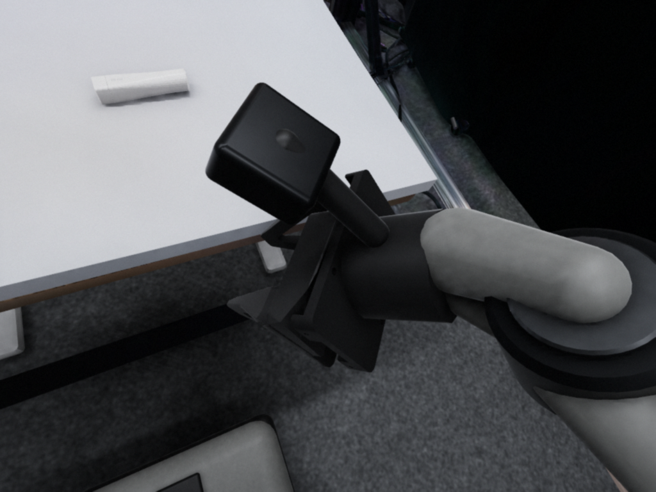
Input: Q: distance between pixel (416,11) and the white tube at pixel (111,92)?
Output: 1.452 m
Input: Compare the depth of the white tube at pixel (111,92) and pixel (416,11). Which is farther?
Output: pixel (416,11)
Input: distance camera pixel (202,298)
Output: 0.886 m
